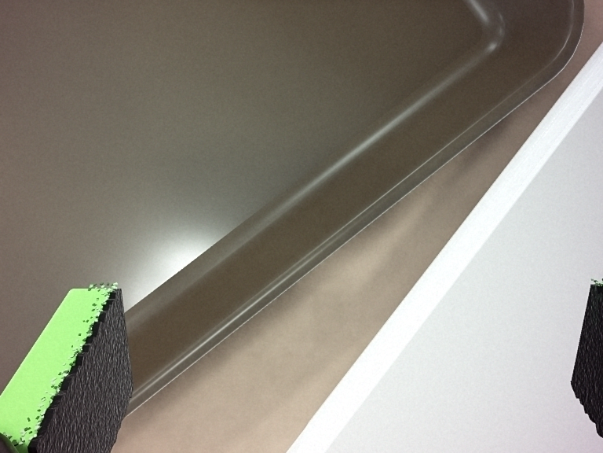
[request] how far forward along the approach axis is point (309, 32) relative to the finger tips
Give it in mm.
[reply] Around 136 millimetres.
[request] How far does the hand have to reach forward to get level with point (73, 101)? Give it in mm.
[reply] Around 113 millimetres.
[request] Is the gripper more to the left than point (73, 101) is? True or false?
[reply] False.
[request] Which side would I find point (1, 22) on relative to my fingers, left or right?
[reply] Left.
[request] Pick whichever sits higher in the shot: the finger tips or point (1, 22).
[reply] Point (1, 22).
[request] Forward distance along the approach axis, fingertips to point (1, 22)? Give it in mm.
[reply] Around 124 millimetres.
